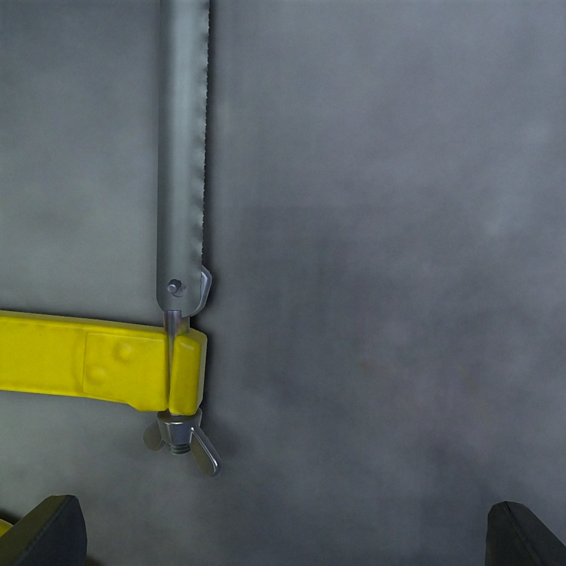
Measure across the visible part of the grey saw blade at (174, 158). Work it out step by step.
Physical size ≈ 1.0 cm
Endpoints: (158, 158), (204, 158)
Size in pixels = 204 - 158 = 46 px
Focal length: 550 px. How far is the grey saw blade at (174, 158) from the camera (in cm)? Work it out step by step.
Distance = focal length * physical size / size in pixels = 550 * 1.0 / 46 = 12.0 cm
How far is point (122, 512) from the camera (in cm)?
15.3
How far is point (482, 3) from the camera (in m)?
0.123
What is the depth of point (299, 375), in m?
0.142
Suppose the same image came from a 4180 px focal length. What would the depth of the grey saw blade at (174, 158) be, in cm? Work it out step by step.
Distance = focal length * physical size / size in pixels = 4180 * 1.0 / 46 = 90.9 cm
